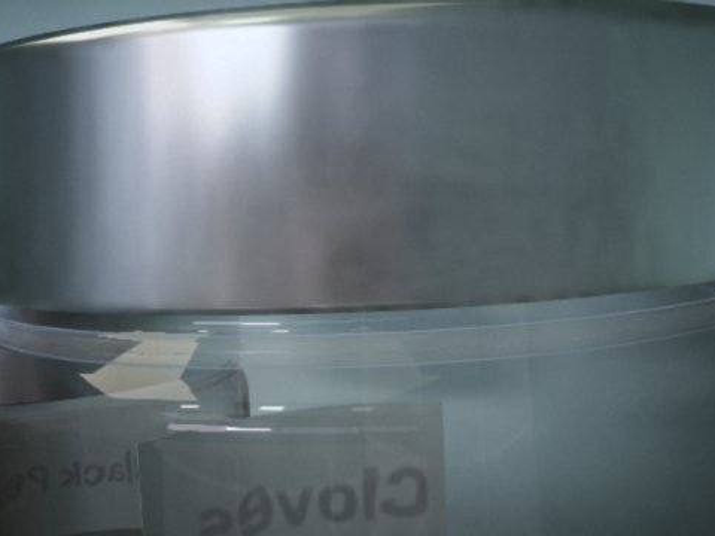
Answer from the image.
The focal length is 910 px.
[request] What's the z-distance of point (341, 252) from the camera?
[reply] 54 millimetres
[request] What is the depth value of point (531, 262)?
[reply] 55 millimetres
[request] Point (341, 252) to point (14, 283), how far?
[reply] 25 millimetres
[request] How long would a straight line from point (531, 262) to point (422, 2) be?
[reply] 17 millimetres
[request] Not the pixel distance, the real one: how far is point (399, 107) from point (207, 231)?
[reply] 14 millimetres
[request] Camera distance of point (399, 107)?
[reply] 53 millimetres
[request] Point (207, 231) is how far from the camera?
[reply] 55 millimetres
